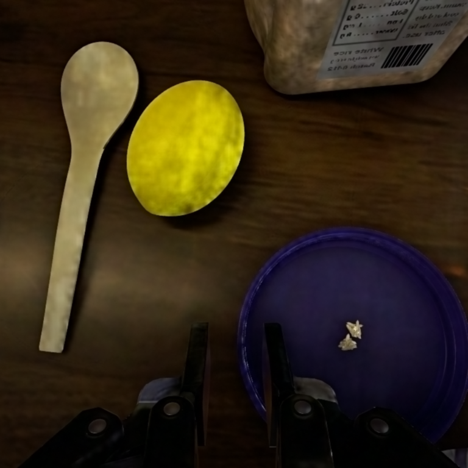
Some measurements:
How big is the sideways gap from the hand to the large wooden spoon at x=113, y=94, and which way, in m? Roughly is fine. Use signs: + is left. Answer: 0.06
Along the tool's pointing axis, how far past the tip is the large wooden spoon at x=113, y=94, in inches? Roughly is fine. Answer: 3
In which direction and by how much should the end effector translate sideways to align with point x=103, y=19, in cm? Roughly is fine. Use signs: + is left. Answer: 7
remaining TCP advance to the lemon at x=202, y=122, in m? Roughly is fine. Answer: 0.03
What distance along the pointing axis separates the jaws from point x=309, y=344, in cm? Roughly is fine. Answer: 2
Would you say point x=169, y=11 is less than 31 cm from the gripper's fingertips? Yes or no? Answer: yes
